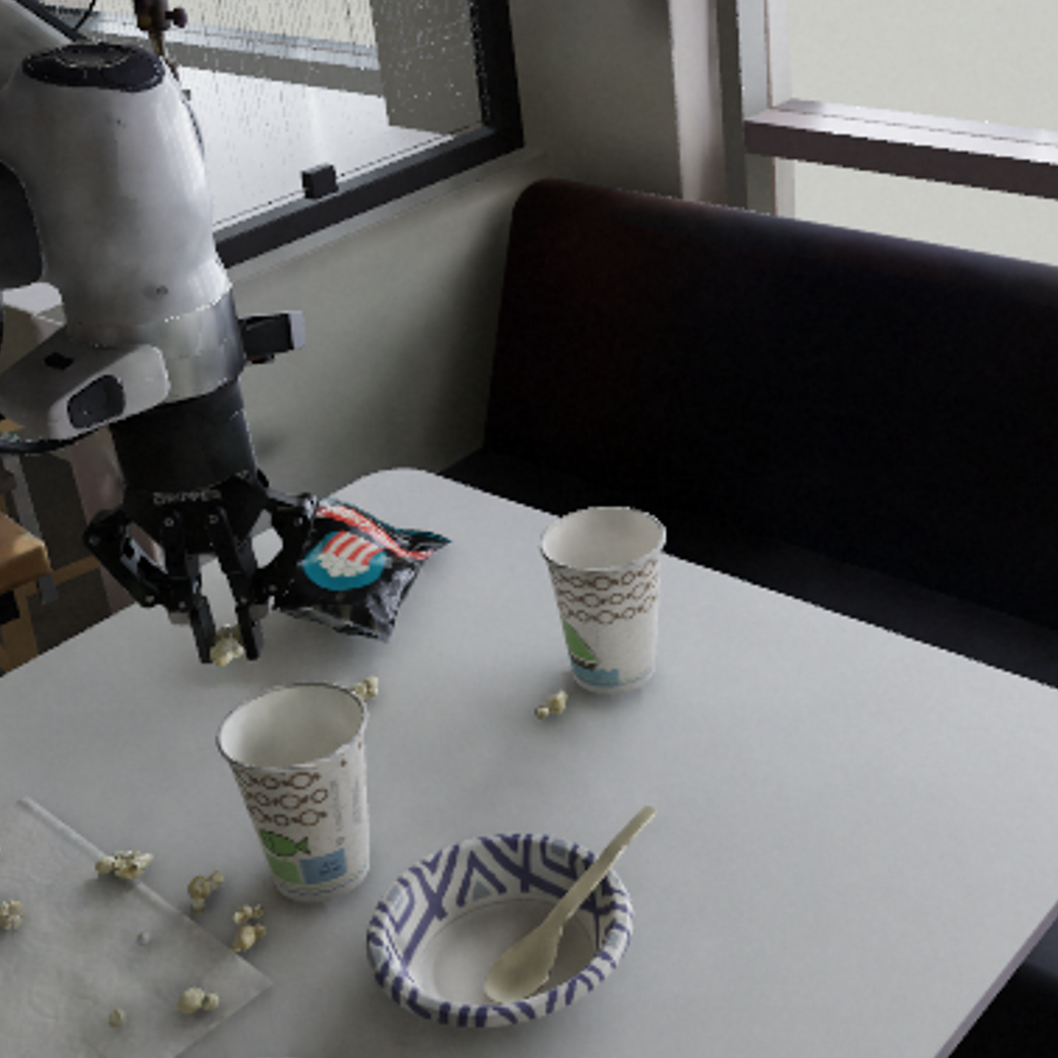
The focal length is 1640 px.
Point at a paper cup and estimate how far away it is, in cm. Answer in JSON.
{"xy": [306, 790], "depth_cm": 95.8}
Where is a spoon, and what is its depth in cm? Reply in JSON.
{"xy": [541, 953], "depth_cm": 93.7}
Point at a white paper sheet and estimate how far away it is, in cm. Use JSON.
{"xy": [46, 1003], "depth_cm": 94.8}
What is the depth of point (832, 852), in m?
1.015
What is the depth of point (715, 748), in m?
1.114
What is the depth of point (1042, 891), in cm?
97.1
